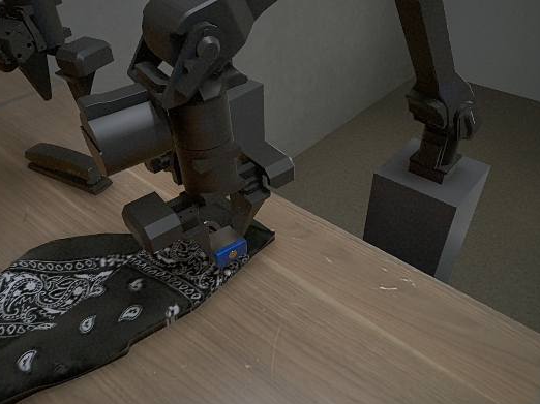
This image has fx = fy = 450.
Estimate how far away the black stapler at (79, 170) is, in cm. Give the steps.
Physical span ≈ 15.2 cm
Opposite edges: (27, 149), (112, 184)
Span in the image = sqrt((112 - 27)^2 + (184 - 149)^2) = 92 px
Distance = focal length * physical span / span in the image = 450 * 15.2 / 92 = 74.3 cm
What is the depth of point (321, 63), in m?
2.155
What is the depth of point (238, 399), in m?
0.443
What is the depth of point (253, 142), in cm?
106.0
